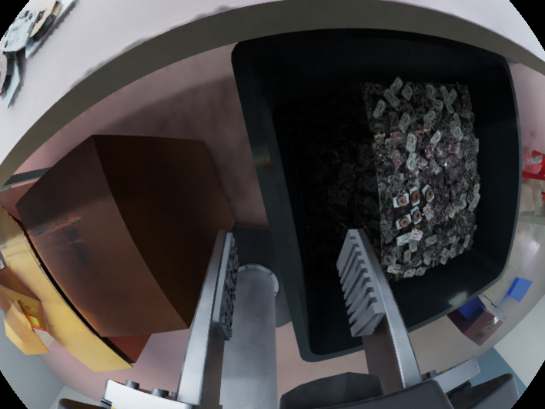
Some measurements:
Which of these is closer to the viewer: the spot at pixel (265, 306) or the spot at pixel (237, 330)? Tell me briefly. The spot at pixel (237, 330), I think.
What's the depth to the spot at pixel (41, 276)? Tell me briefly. Estimated at 27.1 centimeters.
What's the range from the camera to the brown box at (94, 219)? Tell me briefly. Depth: 24.5 centimeters.
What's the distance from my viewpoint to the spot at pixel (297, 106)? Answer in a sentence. The spot at pixel (297, 106) sits about 37.0 centimeters away.
